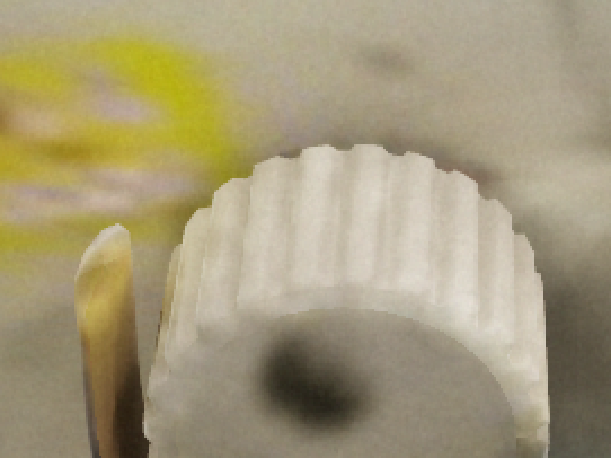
- How much distance separates the camera from the white ridged knob seen at 294,307, in cm?
- Approximately 11.9 cm.
- How far is the surface at 296,156 from where the picture was taken, in cm?
- I'd estimate 14.2 cm.
- Tell me the distance between the surface at 567,219 and the white ridged knob seen at 294,307. Report lengths in cm.
- approx 3.9 cm
- Camera-to-surface at 567,219 range, in cm?
- The camera is 14.2 cm from the surface at 567,219.
- What distance is the surface at 357,247 from the camera at, in cm?
- Its depth is about 12.1 cm.
- Quick one: the surface at 231,217 or the surface at 149,305, which is farther out from the camera?
- The farther one is the surface at 149,305.
- Find the distance between the surface at 357,247 and the surface at 149,305. Report lengths in cm.
- It comes to 4.1 cm.
